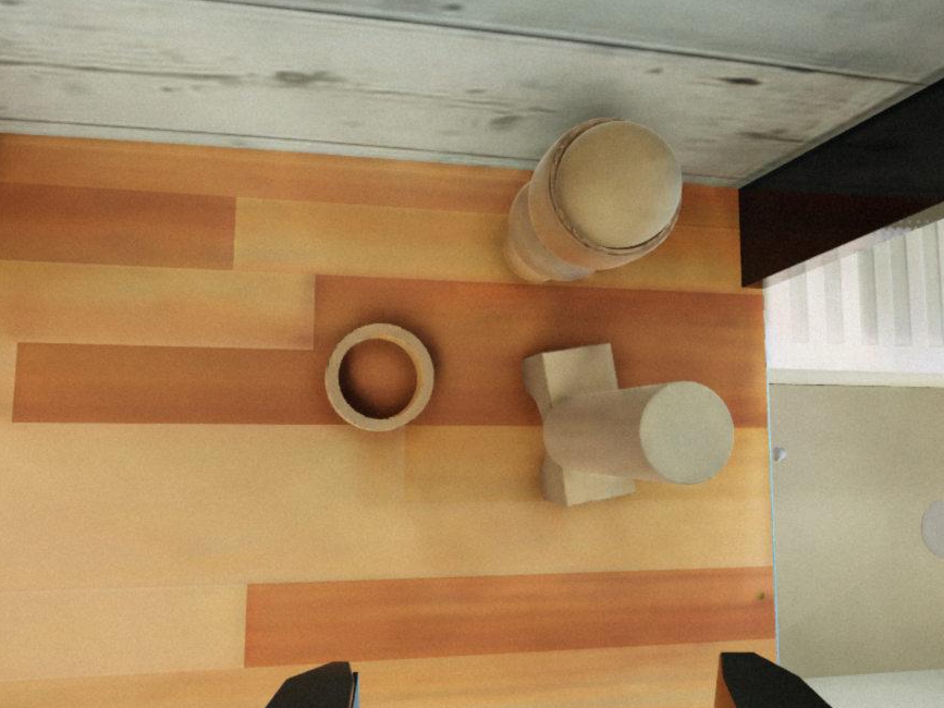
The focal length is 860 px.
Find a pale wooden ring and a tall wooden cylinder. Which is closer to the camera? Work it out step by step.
Pale wooden ring: pixel (391, 423), depth ≈ 32.6 cm
Tall wooden cylinder: pixel (654, 434), depth ≈ 23.8 cm
Comparison: 23.8 < 32.6
Closer to the camera: tall wooden cylinder
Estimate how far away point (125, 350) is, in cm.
32.3
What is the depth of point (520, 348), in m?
0.359
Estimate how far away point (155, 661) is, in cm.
31.2
